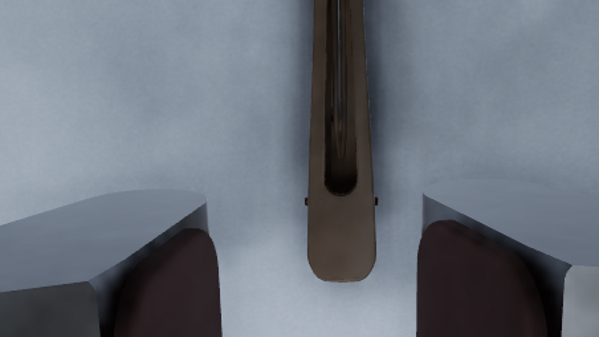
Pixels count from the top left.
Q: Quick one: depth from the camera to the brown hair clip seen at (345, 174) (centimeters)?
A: about 13.7 cm
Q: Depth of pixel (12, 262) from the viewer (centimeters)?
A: about 7.7 cm
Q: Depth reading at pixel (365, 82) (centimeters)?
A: about 12.8 cm
